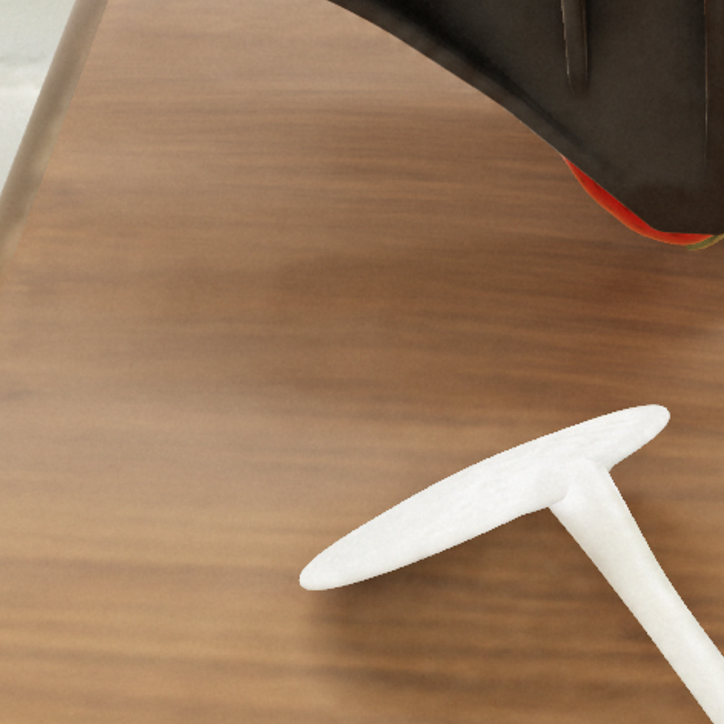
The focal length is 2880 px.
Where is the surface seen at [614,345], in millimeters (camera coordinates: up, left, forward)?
(3, -42, 483)

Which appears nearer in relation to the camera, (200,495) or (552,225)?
(200,495)

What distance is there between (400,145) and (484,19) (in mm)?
87

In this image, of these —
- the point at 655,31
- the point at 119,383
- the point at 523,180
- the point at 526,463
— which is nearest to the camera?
the point at 526,463

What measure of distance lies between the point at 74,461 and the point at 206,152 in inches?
3.50

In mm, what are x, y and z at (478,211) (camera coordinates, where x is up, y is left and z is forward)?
(27, -21, 515)

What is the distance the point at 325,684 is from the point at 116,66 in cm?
17.7

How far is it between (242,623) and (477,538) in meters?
0.040

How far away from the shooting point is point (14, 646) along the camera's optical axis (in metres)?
0.434

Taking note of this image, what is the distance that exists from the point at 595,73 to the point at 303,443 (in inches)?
2.99

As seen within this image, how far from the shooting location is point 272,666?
427 millimetres

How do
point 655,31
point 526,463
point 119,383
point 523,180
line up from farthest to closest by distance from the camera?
point 523,180, point 119,383, point 655,31, point 526,463

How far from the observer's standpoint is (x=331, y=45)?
1.840 feet

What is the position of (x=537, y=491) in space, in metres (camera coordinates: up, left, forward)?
(-0.018, -0.024, 0.397)

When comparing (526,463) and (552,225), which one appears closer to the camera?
(526,463)

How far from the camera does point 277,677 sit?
0.426 meters

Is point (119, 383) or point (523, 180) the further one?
point (523, 180)

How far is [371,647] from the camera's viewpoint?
429 mm

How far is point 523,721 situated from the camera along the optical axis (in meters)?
0.416

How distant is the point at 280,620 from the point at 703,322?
0.321ft

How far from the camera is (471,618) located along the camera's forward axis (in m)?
0.433

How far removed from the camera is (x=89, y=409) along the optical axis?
47.7 centimetres

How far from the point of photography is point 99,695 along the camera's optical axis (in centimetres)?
42.4
